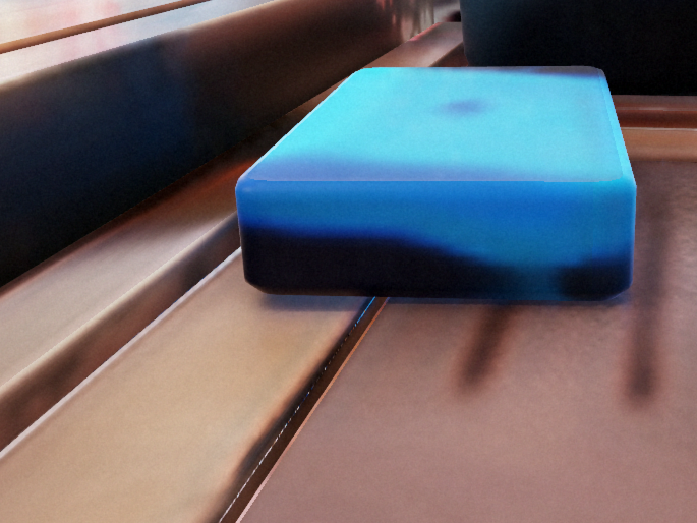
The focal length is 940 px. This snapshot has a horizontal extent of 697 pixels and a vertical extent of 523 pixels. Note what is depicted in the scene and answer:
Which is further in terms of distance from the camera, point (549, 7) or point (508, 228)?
point (549, 7)

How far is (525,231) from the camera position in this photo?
166mm

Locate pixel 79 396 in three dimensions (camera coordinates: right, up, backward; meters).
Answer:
(-0.043, -0.022, -0.159)

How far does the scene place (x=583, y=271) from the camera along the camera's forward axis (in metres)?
0.167

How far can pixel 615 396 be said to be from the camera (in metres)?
0.141

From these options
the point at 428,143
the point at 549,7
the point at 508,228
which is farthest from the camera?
the point at 549,7

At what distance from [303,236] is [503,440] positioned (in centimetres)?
6.0

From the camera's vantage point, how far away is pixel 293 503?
12.3cm

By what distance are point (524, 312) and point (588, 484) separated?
0.172 feet

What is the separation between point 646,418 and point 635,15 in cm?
25.2

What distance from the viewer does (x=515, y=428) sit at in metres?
0.135

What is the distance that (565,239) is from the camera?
165 mm

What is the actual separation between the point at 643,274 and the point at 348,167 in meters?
0.062

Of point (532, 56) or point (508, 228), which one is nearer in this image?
point (508, 228)

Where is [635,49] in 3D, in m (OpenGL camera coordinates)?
(0.112, 0.083, -0.353)

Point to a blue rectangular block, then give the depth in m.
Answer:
[444,160], 0.181 m

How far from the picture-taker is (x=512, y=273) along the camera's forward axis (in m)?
0.170

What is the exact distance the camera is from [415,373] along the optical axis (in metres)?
0.152
